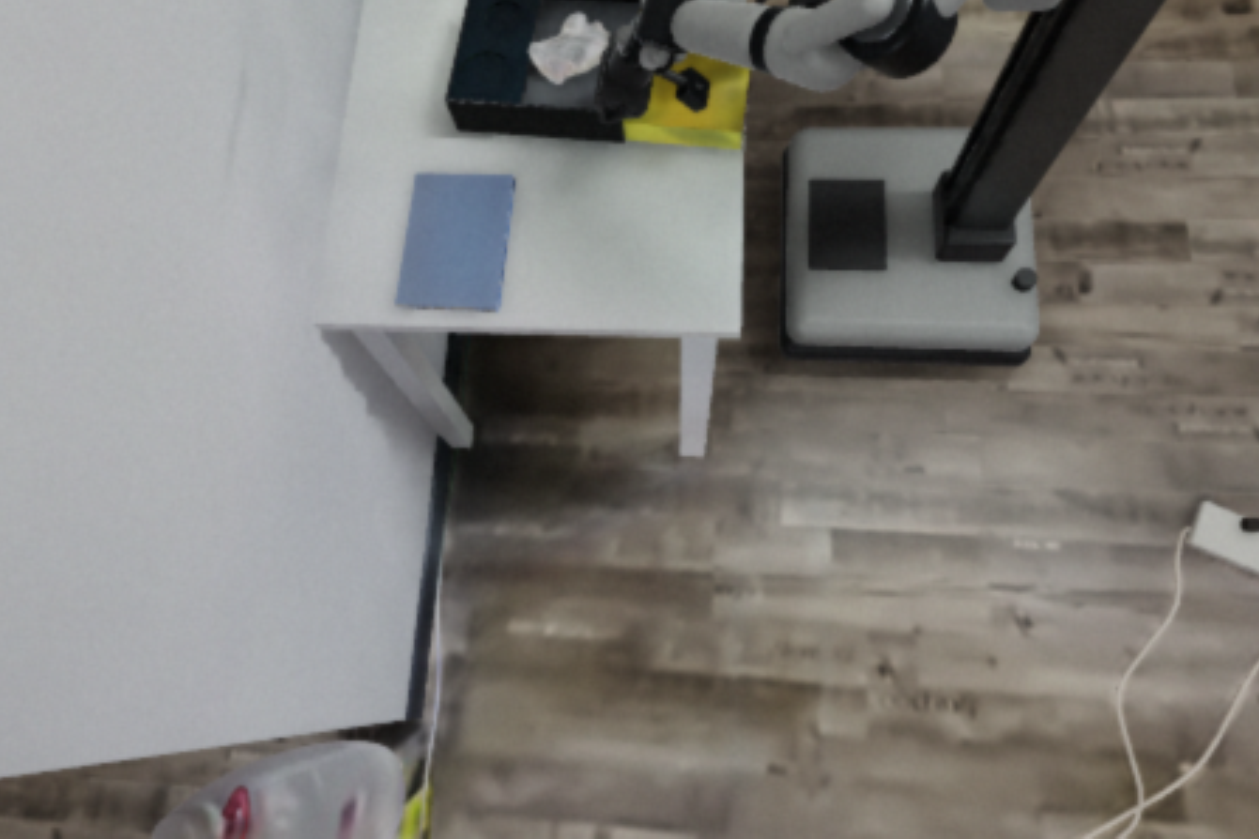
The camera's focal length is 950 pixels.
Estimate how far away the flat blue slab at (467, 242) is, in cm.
138.8
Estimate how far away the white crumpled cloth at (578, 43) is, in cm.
134.3
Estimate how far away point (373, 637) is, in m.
1.626
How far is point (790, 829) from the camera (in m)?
1.759
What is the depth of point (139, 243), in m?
0.936
